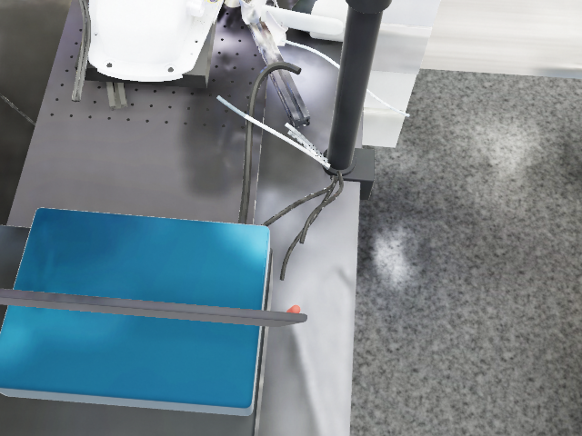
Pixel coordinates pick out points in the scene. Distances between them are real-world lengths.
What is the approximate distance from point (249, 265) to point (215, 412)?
0.138 m

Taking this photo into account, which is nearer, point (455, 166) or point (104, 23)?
point (104, 23)

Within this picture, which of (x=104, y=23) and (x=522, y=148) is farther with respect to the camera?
(x=522, y=148)

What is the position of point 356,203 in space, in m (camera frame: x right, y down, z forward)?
(0.085, -0.018, 0.832)

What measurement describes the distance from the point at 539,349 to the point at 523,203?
0.392 meters

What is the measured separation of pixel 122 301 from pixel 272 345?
0.229 m

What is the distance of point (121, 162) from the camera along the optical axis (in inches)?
33.07

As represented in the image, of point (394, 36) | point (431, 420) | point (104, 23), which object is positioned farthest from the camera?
point (431, 420)

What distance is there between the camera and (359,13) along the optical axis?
59.3cm

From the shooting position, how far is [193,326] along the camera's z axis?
0.586m

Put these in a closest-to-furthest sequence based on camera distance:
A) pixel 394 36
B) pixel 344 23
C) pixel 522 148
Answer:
pixel 344 23 < pixel 394 36 < pixel 522 148

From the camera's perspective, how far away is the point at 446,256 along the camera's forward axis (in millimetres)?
1620

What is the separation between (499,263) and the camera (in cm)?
161.3

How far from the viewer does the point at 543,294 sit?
157.7 cm

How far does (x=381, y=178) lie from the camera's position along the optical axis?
1.721 meters

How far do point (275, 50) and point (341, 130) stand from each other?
0.706 feet

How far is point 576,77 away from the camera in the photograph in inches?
74.29

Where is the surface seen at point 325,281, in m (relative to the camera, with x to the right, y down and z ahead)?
(0.041, 0.076, 0.783)

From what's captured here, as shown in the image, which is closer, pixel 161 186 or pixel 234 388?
pixel 234 388

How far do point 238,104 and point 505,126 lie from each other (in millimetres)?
1142

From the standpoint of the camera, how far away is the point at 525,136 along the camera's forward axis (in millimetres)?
1789

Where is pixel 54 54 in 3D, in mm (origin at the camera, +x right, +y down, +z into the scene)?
(-340, -236, 935)

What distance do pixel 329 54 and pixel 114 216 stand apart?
0.452 metres
